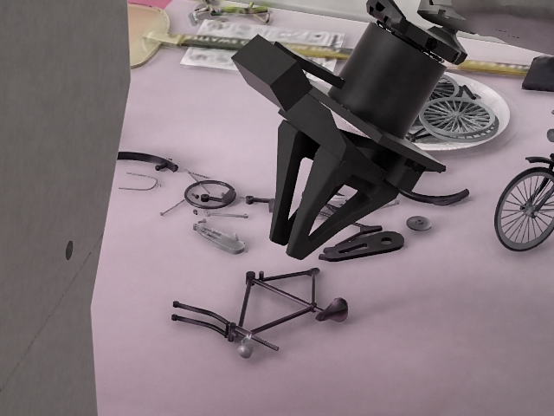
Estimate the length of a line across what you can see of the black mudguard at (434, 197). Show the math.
Actual size ~ 4.5 cm
Opposite edges: (407, 198), (465, 197)
Size in the image = sqrt((465 - 407)**2 + (198 - 197)**2) = 58 px
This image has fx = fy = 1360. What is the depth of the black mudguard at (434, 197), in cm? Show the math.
Distance = focal length * actual size / size in the image = 1360 * 4.5 / 58 = 105.5 cm
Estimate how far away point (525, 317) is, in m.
0.94
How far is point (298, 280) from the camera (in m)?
0.96
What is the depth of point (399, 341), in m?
0.91
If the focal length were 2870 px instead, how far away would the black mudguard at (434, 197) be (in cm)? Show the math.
Distance = focal length * actual size / size in the image = 2870 * 4.5 / 58 = 222.7 cm
